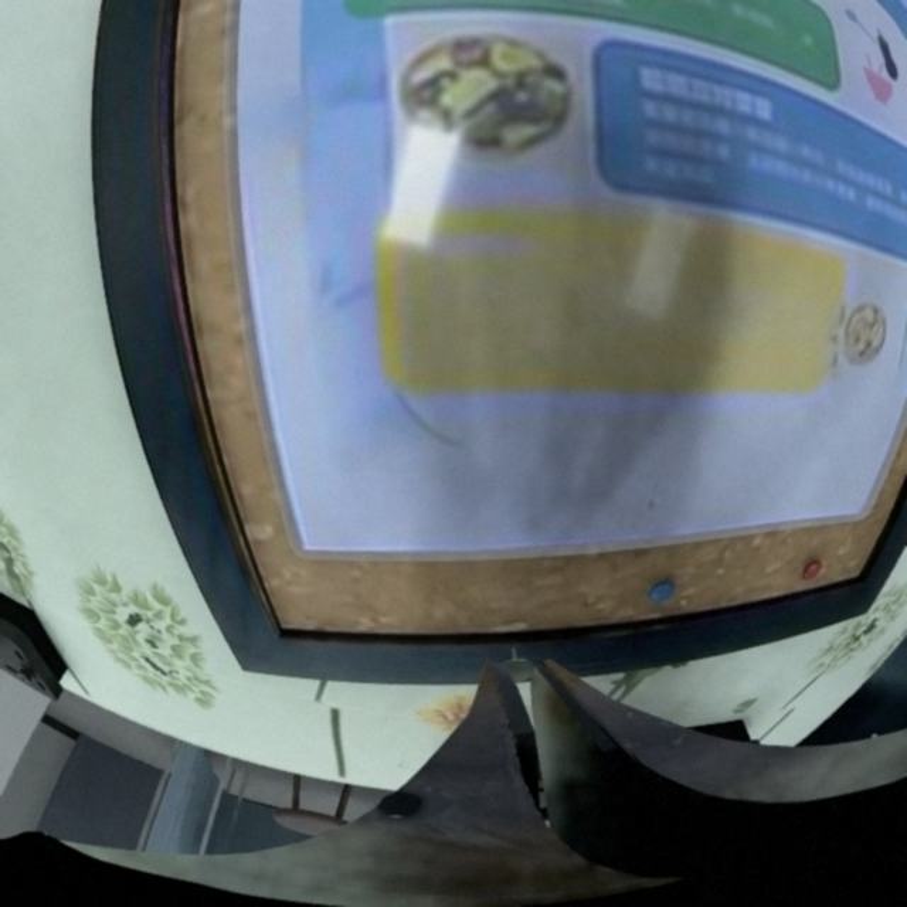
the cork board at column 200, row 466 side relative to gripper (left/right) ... Left.
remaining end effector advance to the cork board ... 28 mm.
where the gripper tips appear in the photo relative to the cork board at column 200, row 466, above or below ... Below.
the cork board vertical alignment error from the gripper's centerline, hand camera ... Up by 40 mm.
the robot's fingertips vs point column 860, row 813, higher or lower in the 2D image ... Higher.
